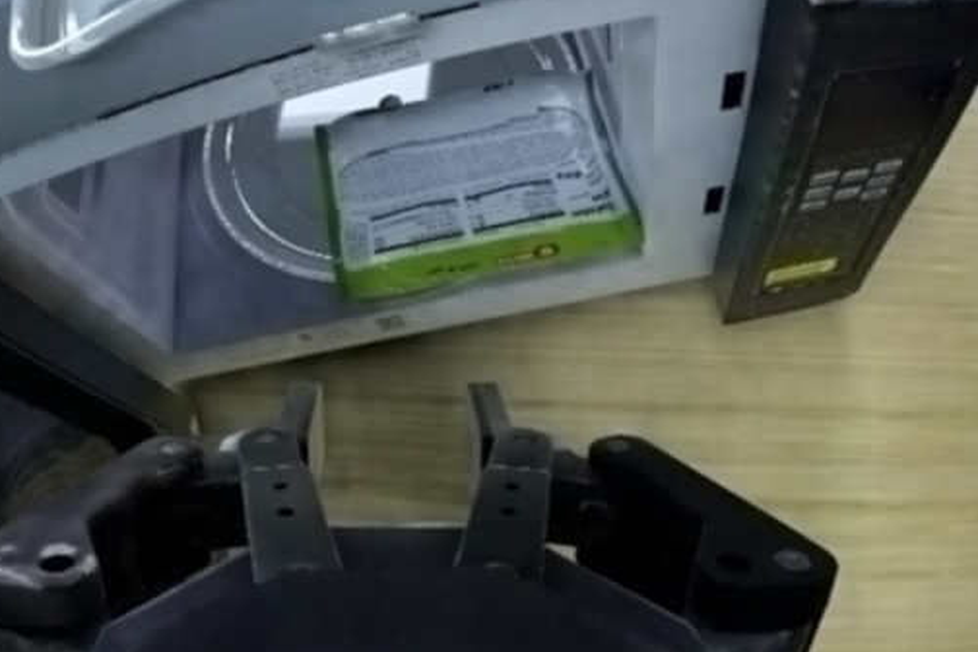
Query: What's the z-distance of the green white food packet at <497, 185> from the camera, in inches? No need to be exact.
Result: Maybe 15 inches.
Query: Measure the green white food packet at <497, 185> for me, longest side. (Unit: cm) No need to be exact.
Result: It's 15 centimetres long.
